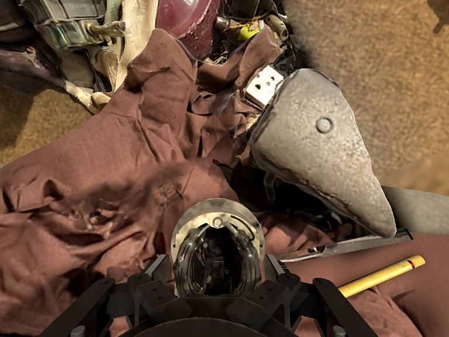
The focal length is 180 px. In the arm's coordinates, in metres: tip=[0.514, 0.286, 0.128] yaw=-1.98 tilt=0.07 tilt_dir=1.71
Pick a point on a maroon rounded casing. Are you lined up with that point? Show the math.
Maroon rounded casing: at (178, 16)
Going straight down, the gripper lands at: (221, 241)
Offset right in the image ≈ -0.066 m
Offset up in the image ≈ 0.314 m
Image right, in the arm's axes = (cos(yaw), sin(yaw)) = (cos(-1.98), sin(-1.98)) = (-0.398, -0.917)
Image up, in the arm's axes = (-sin(yaw), cos(yaw)) = (0.917, -0.398)
Move = offset right × image right + offset up × image up = -0.066 × (-0.398, -0.917) + 0.314 × (0.917, -0.398) = (0.314, -0.064) m
New position = tip + move = (0.514, 0.286) + (0.314, -0.064) = (0.828, 0.222) m
Length of the move = √(0.314² + (-0.064)²) = 0.320 m
Lined up (within 0.02 m)? 0.320 ≥ 0.02, so no
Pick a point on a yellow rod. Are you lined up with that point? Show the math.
Yellow rod: at (387, 274)
Going straight down, the gripper lands at: (221, 241)
Offset right in the image ≈ 0.188 m
Offset up in the image ≈ -0.032 m
Image right, in the arm's axes = (cos(yaw), sin(yaw)) = (cos(-1.98), sin(-1.98)) = (-0.398, -0.917)
Image up, in the arm's axes = (-sin(yaw), cos(yaw)) = (0.917, -0.398)
Move = offset right × image right + offset up × image up = 0.188 × (-0.398, -0.917) + (-0.032) × (0.917, -0.398) = (-0.104, -0.160) m
New position = tip + move = (0.514, 0.286) + (-0.104, -0.160) = (0.410, 0.126) m
Length of the move = √((-0.104)² + (-0.160)²) = 0.191 m
Lined up (within 0.02 m)? 0.191 ≥ 0.02, so no
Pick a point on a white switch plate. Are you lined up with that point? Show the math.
White switch plate: at (268, 77)
Going straight down, the gripper lands at: (221, 241)
Offset right in the image ≈ 0.068 m
Offset up in the image ≈ 0.230 m
Image right, in the arm's axes = (cos(yaw), sin(yaw)) = (cos(-1.98), sin(-1.98)) = (-0.398, -0.917)
Image up, in the arm's axes = (-sin(yaw), cos(yaw)) = (0.917, -0.398)
Move = offset right × image right + offset up × image up = 0.068 × (-0.398, -0.917) + 0.230 × (0.917, -0.398) = (0.184, -0.154) m
New position = tip + move = (0.514, 0.286) + (0.184, -0.154) = (0.698, 0.132) m
Length of the move = √(0.184² + (-0.154)²) = 0.240 m
Lined up (within 0.02 m)? 0.240 ≥ 0.02, so no
